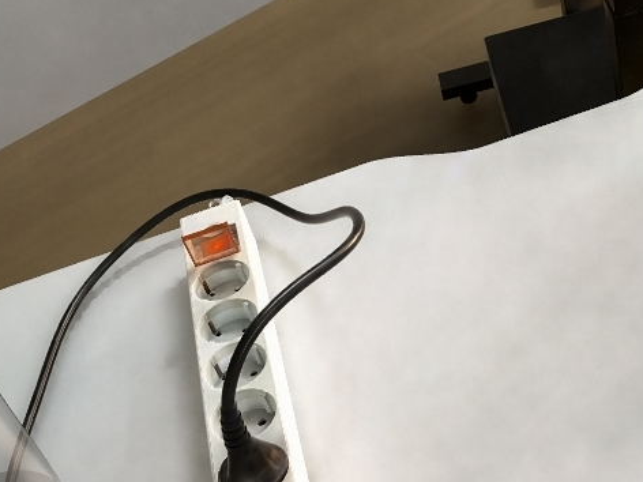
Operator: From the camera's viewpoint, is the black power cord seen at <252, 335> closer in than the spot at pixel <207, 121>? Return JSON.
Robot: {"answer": true}
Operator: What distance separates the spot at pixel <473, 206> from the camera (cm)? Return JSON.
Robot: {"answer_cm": 76.9}
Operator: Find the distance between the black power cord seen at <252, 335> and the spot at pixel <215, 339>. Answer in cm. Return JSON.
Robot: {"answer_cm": 14.8}
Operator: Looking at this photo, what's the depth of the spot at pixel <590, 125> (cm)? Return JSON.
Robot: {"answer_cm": 80.2}
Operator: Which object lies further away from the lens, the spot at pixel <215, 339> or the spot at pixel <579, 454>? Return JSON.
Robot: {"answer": "spot at pixel <215, 339>"}
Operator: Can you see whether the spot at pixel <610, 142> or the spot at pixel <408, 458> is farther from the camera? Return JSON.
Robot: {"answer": "spot at pixel <610, 142>"}
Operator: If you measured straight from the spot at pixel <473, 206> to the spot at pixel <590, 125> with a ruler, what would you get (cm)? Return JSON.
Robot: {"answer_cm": 11.2}
